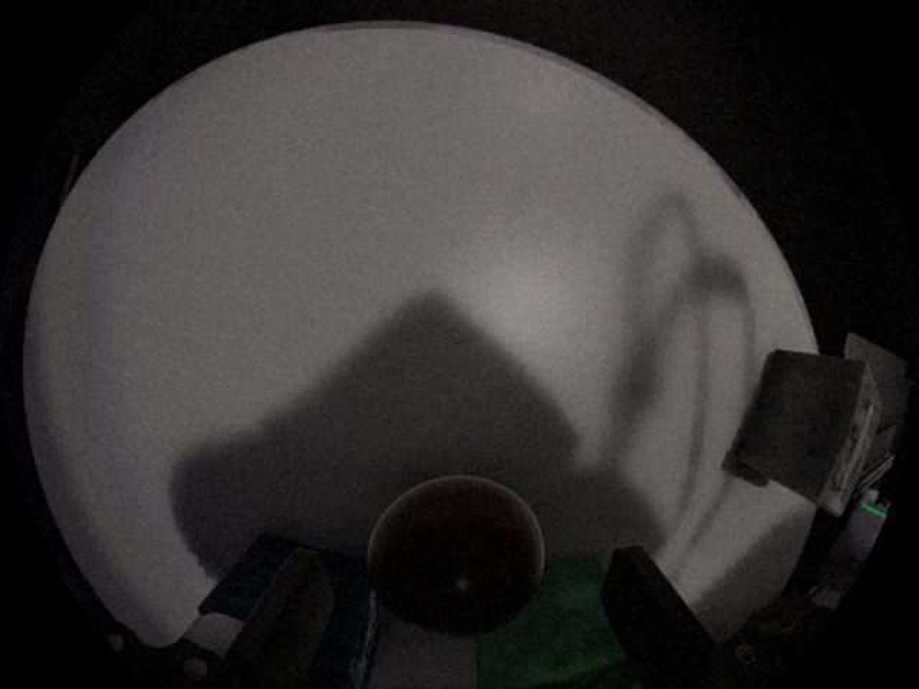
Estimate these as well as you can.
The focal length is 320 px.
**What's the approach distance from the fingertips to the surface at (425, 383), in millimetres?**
31 millimetres

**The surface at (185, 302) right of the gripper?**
no

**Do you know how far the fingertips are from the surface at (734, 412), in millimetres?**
125 millimetres

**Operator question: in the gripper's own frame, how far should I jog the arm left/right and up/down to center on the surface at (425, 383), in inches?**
left 0.5 inches, up 1.8 inches

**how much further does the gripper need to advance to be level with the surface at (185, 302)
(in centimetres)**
3.1 centimetres

